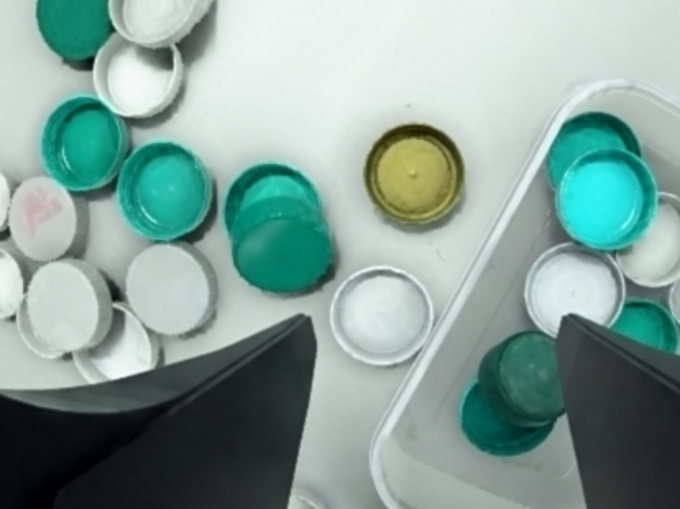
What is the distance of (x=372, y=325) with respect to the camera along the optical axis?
0.840 feet

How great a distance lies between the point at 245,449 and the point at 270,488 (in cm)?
1.7

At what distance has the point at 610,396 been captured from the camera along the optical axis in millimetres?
89

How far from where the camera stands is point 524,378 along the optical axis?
225 mm

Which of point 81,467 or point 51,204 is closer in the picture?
point 81,467

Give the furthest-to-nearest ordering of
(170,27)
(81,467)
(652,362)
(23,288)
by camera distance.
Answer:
(23,288) → (170,27) → (652,362) → (81,467)

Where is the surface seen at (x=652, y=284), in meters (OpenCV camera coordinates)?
(0.128, 0.016, 0.231)

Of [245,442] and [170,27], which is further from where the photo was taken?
[170,27]

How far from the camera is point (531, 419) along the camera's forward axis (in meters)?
0.221

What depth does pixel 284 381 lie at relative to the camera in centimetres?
10.8

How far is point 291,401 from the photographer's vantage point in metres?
0.113

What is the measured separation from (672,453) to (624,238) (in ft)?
0.582

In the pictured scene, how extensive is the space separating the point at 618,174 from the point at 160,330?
0.200 m

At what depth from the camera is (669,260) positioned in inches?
9.43

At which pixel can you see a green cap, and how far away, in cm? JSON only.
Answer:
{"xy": [283, 242], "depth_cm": 23.3}

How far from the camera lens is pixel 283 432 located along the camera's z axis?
0.354 feet

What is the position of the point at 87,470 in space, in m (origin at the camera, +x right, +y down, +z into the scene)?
(-0.022, 0.019, 0.048)

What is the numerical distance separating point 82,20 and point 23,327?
5.59 inches
